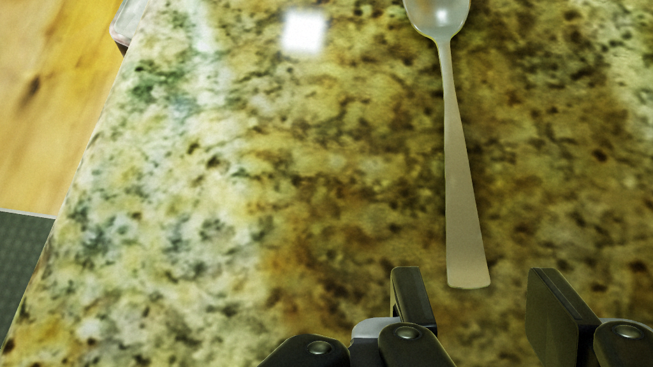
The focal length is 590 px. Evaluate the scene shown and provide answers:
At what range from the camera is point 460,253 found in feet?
0.743

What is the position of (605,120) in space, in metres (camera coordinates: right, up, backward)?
(0.121, 0.028, -0.254)

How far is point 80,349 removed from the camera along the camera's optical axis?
8.68 inches

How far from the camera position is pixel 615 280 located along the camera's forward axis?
221 millimetres

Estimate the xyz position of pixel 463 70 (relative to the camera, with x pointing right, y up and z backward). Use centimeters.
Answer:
(6.4, 5.2, -27.1)

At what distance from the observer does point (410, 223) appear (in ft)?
0.776

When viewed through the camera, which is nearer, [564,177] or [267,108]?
[564,177]

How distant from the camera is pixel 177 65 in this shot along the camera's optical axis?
28.3 cm

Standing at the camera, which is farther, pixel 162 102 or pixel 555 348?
pixel 162 102

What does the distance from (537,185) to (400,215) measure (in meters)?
0.058

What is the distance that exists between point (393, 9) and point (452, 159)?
95 mm

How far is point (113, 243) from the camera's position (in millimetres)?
241

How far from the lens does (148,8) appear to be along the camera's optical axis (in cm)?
30.6

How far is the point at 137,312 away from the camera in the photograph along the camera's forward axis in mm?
226

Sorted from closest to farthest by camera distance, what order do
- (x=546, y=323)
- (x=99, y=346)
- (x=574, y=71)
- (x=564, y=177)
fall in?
(x=546, y=323), (x=99, y=346), (x=564, y=177), (x=574, y=71)

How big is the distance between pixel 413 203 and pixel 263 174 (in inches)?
2.56

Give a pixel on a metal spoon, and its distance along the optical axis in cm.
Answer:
[465,274], 22.3 cm

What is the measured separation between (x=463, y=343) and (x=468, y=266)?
0.095 ft
